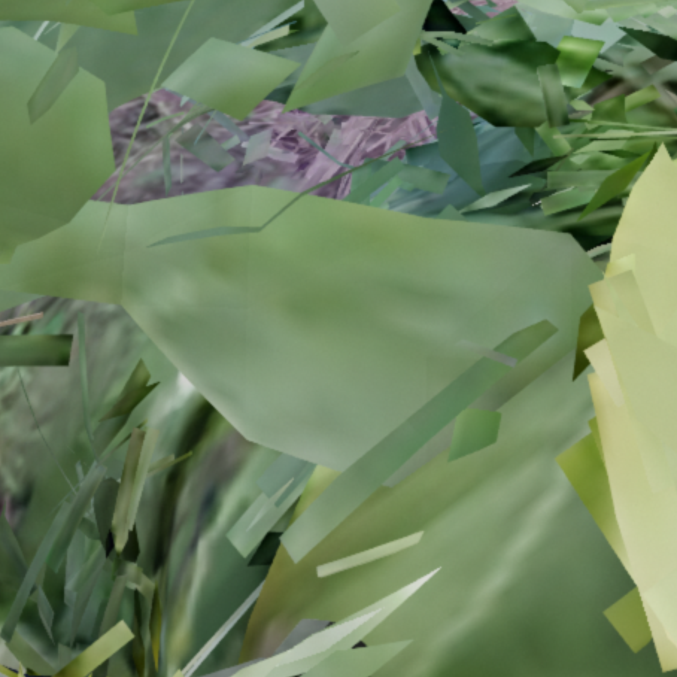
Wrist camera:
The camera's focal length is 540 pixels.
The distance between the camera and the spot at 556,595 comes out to 54mm.
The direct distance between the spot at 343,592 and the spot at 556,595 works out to 41mm.
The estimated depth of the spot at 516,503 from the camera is 74mm.
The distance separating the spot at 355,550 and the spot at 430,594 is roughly 24mm.
